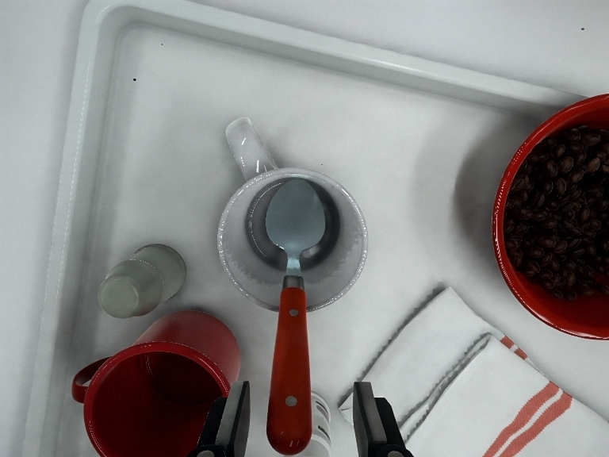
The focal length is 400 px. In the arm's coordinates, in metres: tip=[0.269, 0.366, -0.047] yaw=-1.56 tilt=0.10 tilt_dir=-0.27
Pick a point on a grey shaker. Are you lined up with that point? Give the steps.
Grey shaker: pixel (168, 270)
Spot straight below the gripper: (300, 387)
Offset right in the picture ≈ -0.092 m
Offset up in the picture ≈ 0.029 m
Picture right, in the arm's axes = (cos(yaw), sin(yaw)) = (cos(-1.56), sin(-1.56)) = (0.011, -1.000)
Picture up, in the arm's axes = (-sin(yaw), cos(yaw)) = (1.000, 0.011)
Move = offset right × picture right + offset up × picture up = -0.092 × (0.011, -1.000) + 0.029 × (1.000, 0.011) = (0.028, 0.092) m
Target = tip + move = (0.269, 0.366) + (0.028, 0.092) = (0.297, 0.458) m
Distance to move = √(0.028² + 0.092²) = 0.096 m
Lined up (within 0.02 m)? 0.096 ≥ 0.02, so no
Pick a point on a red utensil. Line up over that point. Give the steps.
Red utensil: pixel (306, 215)
Spot straight below the gripper: (300, 387)
Offset right in the picture ≈ 0.007 m
Offset up in the picture ≈ 0.067 m
Picture right, in the arm's axes = (cos(yaw), sin(yaw)) = (cos(-1.56), sin(-1.56)) = (0.011, -1.000)
Picture up, in the arm's axes = (-sin(yaw), cos(yaw)) = (1.000, 0.011)
Move = offset right × picture right + offset up × picture up = 0.007 × (0.011, -1.000) + 0.067 × (1.000, 0.011) = (0.067, -0.006) m
Target = tip + move = (0.269, 0.366) + (0.067, -0.006) = (0.336, 0.360) m
Distance to move = √(0.067² + (-0.006)²) = 0.067 m
Already lined up (within 0.02 m)? 0.067 ≥ 0.02, so no
